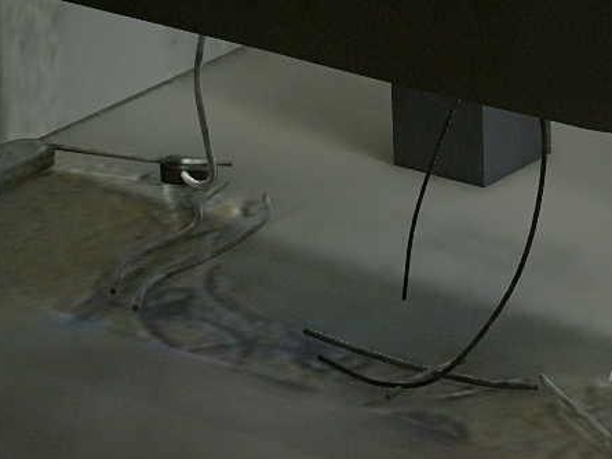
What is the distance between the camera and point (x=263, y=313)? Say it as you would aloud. four hundred seventy-six centimetres
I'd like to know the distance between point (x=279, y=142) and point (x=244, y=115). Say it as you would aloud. eleven centimetres
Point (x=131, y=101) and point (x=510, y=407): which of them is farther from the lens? point (x=131, y=101)
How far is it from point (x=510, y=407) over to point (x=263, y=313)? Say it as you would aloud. thirty-nine centimetres
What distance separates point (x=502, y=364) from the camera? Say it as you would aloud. four hundred sixty centimetres
